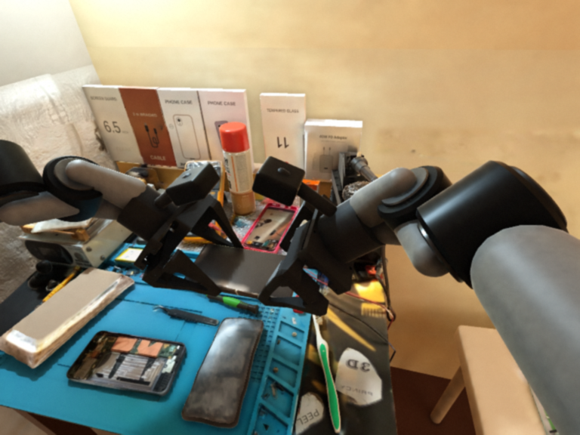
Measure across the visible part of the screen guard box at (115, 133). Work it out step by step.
Actual size ~ 18.6 cm
Edges: (101, 85), (123, 161)
Size in the image = sqrt((123 - 101)**2 + (161 - 85)**2) = 79 px
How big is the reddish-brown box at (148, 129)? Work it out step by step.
Actual size ~ 18.6 cm
Edges: (139, 86), (156, 165)
Size in the image = sqrt((156 - 139)**2 + (165 - 86)**2) = 81 px
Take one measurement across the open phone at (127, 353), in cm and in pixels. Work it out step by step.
Actual size ~ 8.0 cm
Edges: (121, 389), (131, 334)
Size in the image = sqrt((131 - 121)**2 + (389 - 334)**2) = 56 px
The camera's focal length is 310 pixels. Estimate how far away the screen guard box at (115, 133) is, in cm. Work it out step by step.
Distance = focal length * actual size / size in the image = 310 * 18.6 / 79 = 73.0 cm
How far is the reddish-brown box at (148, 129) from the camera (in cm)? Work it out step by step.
Distance = focal length * actual size / size in the image = 310 * 18.6 / 81 = 71.2 cm
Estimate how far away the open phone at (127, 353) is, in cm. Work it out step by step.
Distance = focal length * actual size / size in the image = 310 * 8.0 / 56 = 44.3 cm
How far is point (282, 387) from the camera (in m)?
0.40
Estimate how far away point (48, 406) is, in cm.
39.4
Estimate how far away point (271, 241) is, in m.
0.62
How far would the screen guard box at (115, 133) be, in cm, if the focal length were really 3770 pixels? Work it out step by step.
Distance = focal length * actual size / size in the image = 3770 * 18.6 / 79 = 887.6 cm
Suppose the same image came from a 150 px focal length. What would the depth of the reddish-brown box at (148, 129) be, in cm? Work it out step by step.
Distance = focal length * actual size / size in the image = 150 * 18.6 / 81 = 34.4 cm
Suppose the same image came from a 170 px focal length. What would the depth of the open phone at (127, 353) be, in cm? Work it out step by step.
Distance = focal length * actual size / size in the image = 170 * 8.0 / 56 = 24.3 cm
